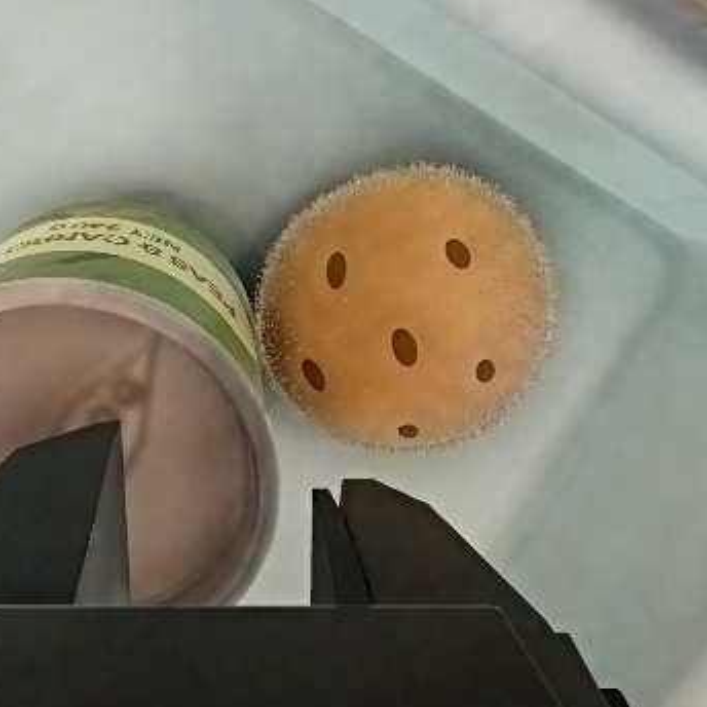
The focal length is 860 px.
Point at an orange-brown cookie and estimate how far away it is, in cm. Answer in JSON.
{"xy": [418, 270], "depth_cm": 15.2}
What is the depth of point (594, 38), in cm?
11.6
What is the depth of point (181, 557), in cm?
14.0
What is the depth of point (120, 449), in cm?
10.1
